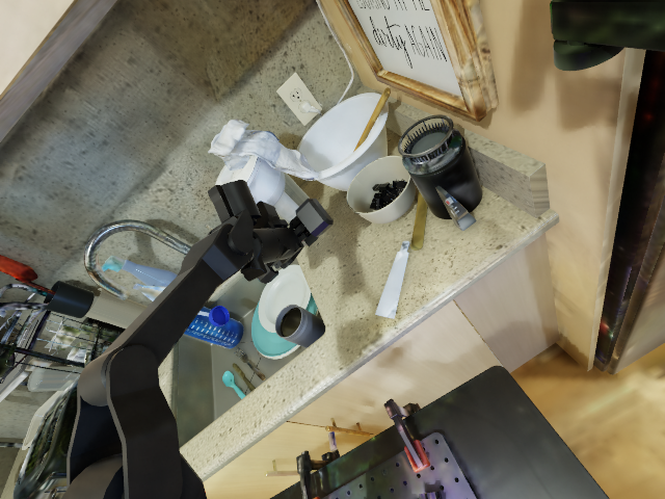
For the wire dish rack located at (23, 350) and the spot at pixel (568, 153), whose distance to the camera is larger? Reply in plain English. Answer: Between the wire dish rack located at (23, 350) and the spot at pixel (568, 153), the more distant from the lens is the wire dish rack located at (23, 350).
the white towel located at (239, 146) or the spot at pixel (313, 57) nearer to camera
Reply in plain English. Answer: Of the white towel located at (239, 146) and the spot at pixel (313, 57), the shallower in depth is the white towel located at (239, 146).
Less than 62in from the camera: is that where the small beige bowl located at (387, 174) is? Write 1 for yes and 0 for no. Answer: 1
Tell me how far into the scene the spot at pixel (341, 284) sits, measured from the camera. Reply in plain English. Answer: The camera sees the spot at pixel (341, 284) at a depth of 26.2in.
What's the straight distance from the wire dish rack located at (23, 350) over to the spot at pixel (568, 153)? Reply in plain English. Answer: The distance from the wire dish rack located at (23, 350) to the spot at pixel (568, 153) is 47.5in.
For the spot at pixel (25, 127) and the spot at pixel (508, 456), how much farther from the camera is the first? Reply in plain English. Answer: Along the optical axis, the spot at pixel (25, 127) is offset behind the spot at pixel (508, 456) by 9.5in.
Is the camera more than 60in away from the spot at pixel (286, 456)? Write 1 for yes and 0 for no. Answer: 0
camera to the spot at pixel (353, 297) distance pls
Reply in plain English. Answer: In this image, the depth of the spot at pixel (353, 297) is roughly 24.7in.
